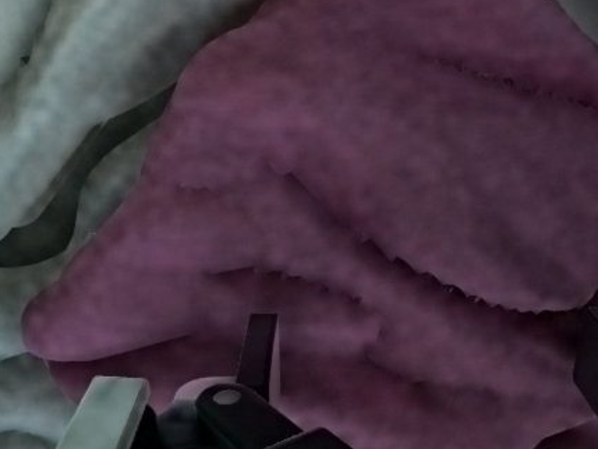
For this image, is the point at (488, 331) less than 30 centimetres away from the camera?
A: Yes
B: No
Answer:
A: Yes
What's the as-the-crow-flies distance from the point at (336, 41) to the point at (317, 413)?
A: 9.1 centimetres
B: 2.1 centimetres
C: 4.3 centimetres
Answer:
A: 9.1 centimetres
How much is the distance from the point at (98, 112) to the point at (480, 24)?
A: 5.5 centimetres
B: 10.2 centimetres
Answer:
B: 10.2 centimetres
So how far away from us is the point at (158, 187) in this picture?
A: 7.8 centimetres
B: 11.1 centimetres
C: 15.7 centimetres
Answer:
C: 15.7 centimetres
